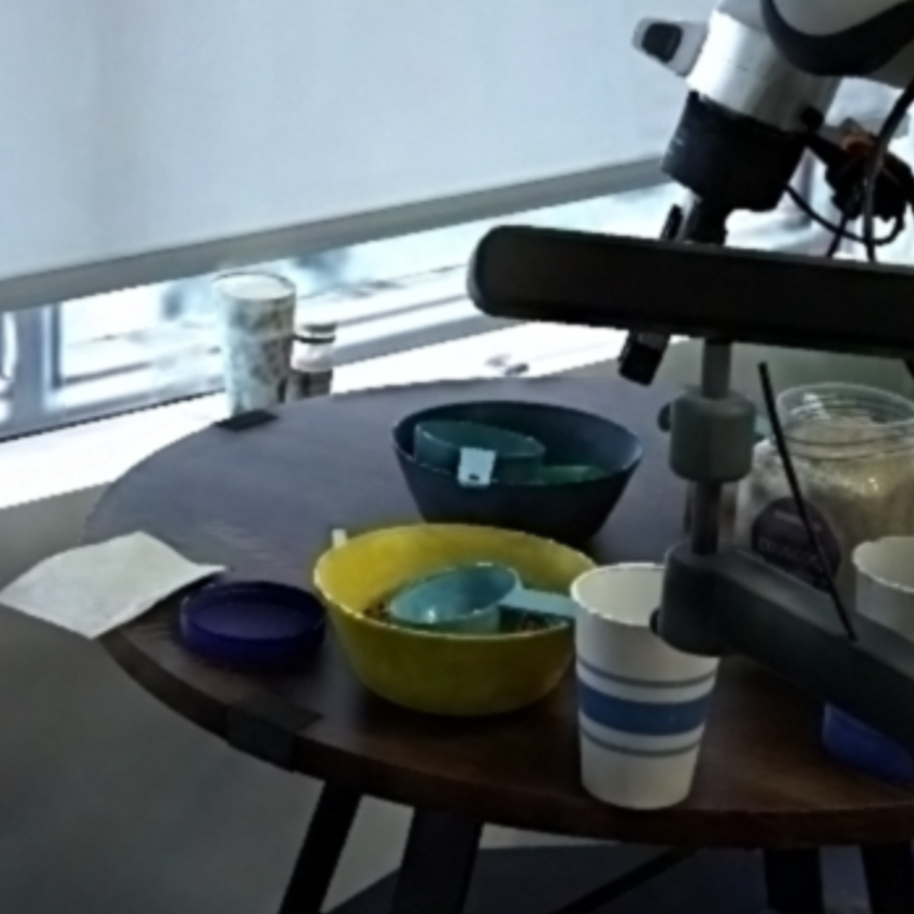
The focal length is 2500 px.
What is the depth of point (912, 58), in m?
1.357
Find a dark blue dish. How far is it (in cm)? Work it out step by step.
Location: (263, 611)
Edge pixels: (181, 621), (327, 621)
Size in pixels = 327 - 181 = 146 px
Physical size ≈ 9.0 cm
Distance from the camera = focal length · physical size / size in pixels = 2500 · 9.0 / 146 = 154.1 cm
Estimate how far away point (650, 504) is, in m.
1.799
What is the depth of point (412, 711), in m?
1.462
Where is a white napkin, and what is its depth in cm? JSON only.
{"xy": [106, 587], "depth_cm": 160.5}
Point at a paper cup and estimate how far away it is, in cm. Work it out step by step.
Location: (653, 768)
Edge pixels: (641, 563), (655, 809)
Size in pixels = √((655 - 641)² + (809 - 563)²) = 246 px
Physical size ≈ 13.6 cm
Distance from the camera = focal length · physical size / size in pixels = 2500 · 13.6 / 246 = 138.2 cm
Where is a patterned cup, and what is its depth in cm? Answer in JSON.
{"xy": [263, 365], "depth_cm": 245.1}
